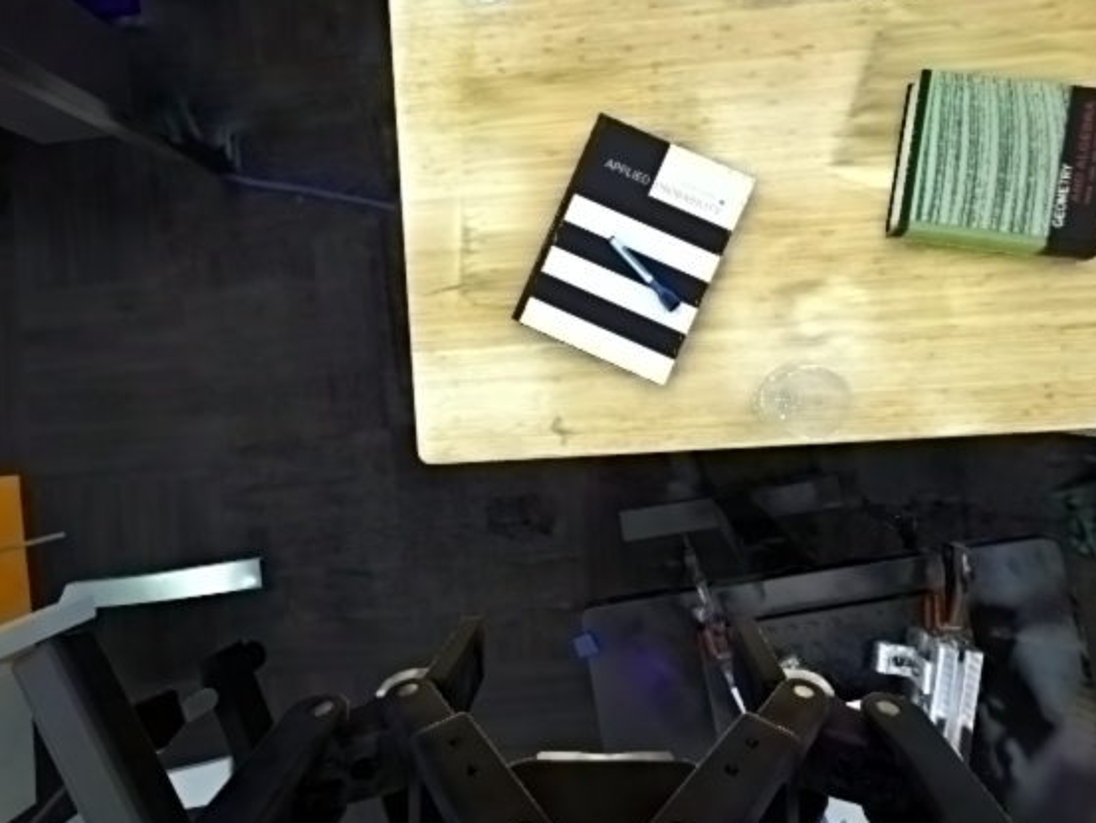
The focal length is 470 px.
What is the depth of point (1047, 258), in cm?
59.1
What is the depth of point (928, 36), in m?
0.59
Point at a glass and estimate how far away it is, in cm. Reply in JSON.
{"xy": [827, 411], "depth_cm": 52.3}
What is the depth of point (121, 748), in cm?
28.4
